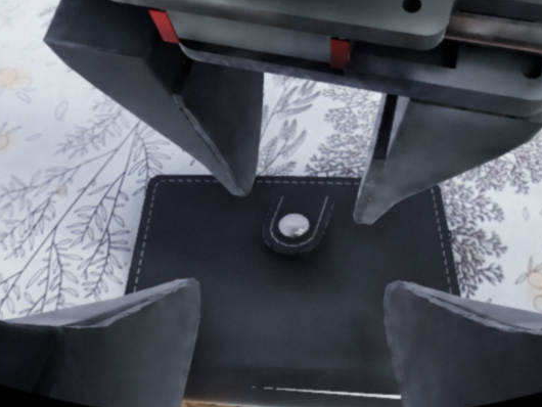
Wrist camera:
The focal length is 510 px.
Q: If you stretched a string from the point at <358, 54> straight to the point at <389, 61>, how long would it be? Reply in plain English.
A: Looks like 0.5 cm.
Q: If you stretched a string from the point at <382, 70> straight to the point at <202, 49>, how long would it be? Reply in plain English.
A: Looks like 2.9 cm.
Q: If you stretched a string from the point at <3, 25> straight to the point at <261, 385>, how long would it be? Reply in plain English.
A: Looks like 23.5 cm.
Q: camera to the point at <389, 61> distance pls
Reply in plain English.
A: Looks like 7.5 cm.
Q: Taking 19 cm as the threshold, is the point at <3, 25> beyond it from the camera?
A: Yes
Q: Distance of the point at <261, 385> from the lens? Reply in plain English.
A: Roughly 14.6 cm from the viewpoint.
